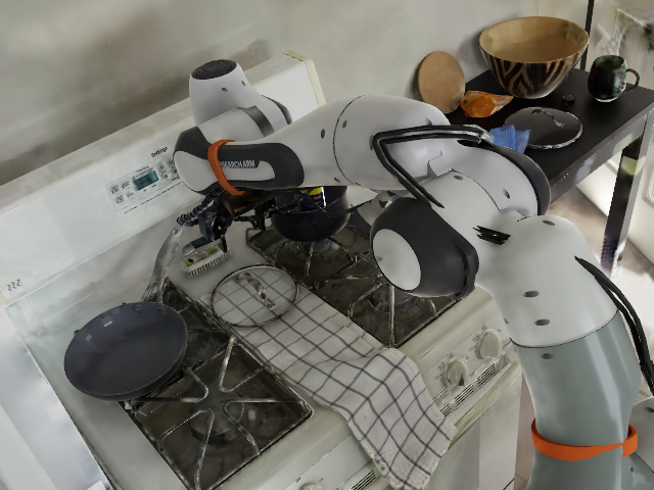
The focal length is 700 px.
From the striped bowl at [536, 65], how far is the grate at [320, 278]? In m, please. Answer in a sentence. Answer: Measured in 3D, the distance from the striped bowl at [536, 65] to the grate at [320, 278] is 1.02 metres.
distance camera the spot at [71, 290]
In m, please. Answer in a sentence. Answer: The distance from the camera to the spot at [71, 290] is 1.33 metres.
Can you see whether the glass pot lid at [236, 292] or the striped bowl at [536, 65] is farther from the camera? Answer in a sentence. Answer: Between the glass pot lid at [236, 292] and the striped bowl at [536, 65], the more distant from the lens is the striped bowl.
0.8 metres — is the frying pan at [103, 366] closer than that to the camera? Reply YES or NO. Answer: NO
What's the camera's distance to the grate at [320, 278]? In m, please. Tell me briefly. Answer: The grate at [320, 278] is at a depth of 1.30 metres.
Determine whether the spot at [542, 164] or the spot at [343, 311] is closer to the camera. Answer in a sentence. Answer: Between the spot at [542, 164] and the spot at [343, 311], the lens is nearest to the spot at [343, 311].
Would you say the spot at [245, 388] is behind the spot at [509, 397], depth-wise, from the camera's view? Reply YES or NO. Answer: NO
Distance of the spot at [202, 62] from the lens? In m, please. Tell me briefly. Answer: The spot at [202, 62] sits 1.54 metres from the camera.
